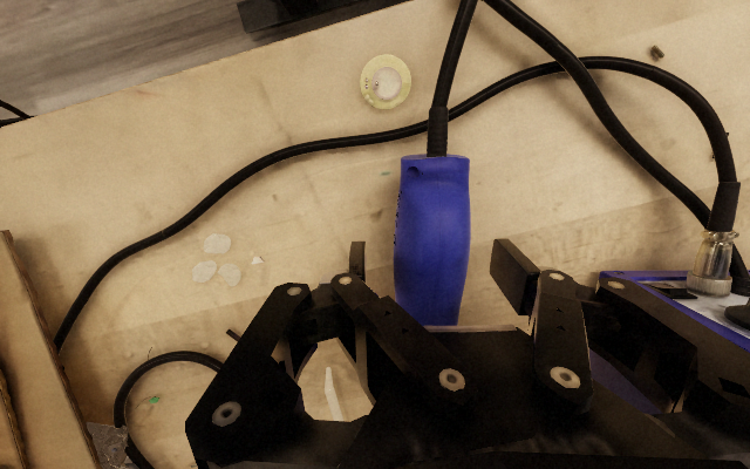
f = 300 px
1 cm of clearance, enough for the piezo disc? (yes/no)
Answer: no
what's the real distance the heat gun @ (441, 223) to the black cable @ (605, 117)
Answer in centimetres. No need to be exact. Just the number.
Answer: 11
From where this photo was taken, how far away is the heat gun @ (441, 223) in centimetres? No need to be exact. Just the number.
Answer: 13
